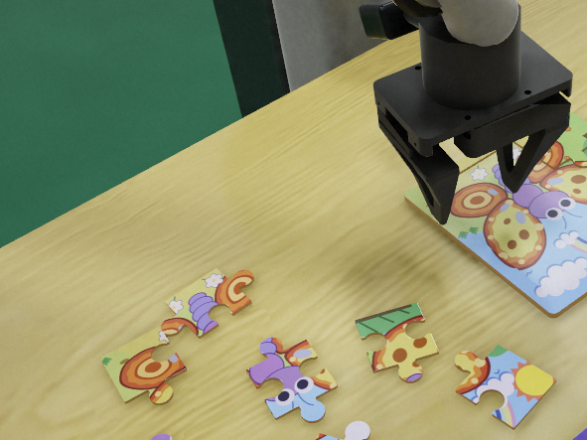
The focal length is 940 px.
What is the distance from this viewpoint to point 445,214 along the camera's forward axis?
23.42 inches

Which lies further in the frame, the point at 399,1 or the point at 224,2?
the point at 224,2

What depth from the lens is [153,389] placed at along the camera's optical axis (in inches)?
23.06

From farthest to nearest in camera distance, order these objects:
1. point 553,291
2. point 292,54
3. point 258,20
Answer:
point 258,20, point 292,54, point 553,291

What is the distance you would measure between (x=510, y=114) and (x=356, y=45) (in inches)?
14.54

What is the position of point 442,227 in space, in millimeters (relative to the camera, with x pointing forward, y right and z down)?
(643, 102, 5)

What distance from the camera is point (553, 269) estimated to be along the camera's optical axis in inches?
23.71

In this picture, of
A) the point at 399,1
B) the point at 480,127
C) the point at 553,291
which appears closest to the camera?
the point at 399,1

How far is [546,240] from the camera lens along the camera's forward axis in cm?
62.1

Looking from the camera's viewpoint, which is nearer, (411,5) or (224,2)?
(411,5)

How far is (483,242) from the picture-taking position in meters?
0.625

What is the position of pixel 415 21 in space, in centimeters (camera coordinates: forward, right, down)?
(57.7, 7.5, -12.2)

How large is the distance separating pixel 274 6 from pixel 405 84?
37.2 centimetres

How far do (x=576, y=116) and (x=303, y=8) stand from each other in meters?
0.286

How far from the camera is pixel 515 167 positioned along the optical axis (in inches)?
23.80

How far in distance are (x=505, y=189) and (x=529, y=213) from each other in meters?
0.029

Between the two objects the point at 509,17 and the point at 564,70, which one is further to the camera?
the point at 564,70

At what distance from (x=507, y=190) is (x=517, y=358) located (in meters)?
0.147

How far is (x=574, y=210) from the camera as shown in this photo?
2.089 ft

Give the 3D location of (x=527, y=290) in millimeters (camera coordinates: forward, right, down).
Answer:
(590, 148, 45)

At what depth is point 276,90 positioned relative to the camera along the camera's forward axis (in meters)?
1.055

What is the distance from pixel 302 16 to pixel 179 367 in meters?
0.403

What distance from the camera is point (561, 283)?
23.35 inches
